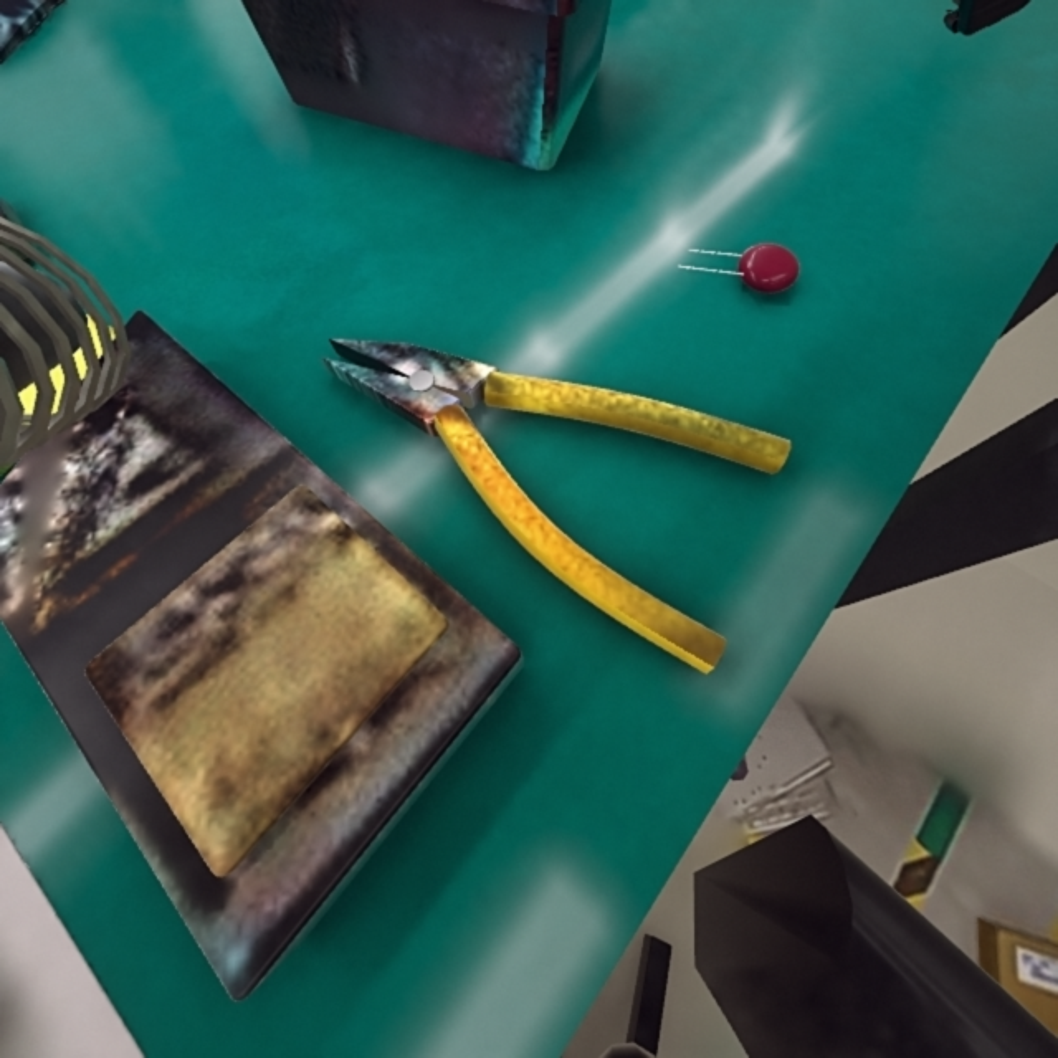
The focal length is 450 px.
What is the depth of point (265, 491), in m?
0.11
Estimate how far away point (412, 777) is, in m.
0.08
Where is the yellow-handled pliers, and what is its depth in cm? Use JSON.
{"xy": [460, 381], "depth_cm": 13.4}
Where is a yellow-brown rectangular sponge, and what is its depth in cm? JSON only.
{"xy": [273, 615], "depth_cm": 9.2}
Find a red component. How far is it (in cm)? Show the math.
Pixel: (756, 271)
Edges: (737, 267), (799, 267)
Size in pixels = 799 - 737 = 62 px
Real size ≈ 2.0 cm
Distance = focal length × real size / size in pixels = 450 × 2.0 / 62 = 14.5 cm
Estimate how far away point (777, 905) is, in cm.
28.0
